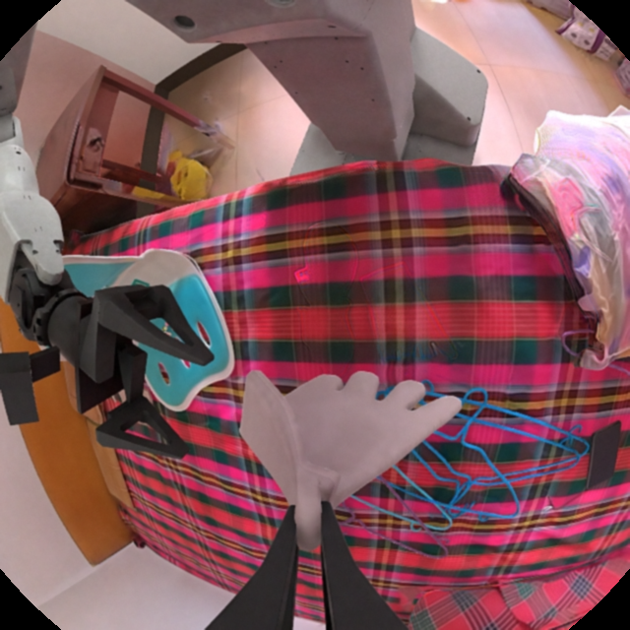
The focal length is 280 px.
teleop check: sideways distance from claw to the blue hanger @ <464, 429>? Tell me briefly.
Answer:
Roughly 239 mm to the right for the blue hanger @ <464, 429>.
Suppose you drive the end effector forward by 400 mm. Would you still come up short of the blue hanger @ <464, 429>?
Answer:
no
